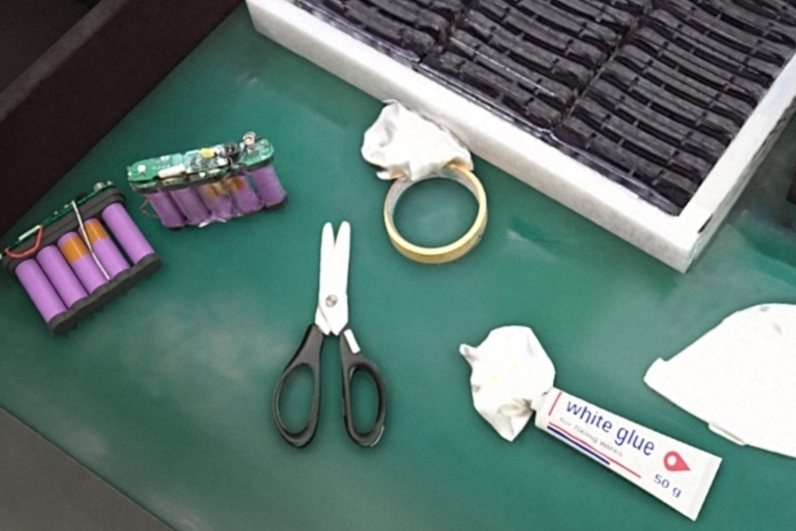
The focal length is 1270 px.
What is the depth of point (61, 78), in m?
1.047
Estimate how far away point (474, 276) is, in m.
1.037
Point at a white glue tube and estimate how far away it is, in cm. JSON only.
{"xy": [610, 440], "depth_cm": 93.4}
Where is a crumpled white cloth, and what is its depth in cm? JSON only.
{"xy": [496, 397], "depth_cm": 96.1}
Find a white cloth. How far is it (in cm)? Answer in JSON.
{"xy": [396, 130], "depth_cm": 108.7}
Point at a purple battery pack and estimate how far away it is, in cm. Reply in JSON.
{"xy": [41, 246], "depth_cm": 106.2}
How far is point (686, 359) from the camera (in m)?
0.981
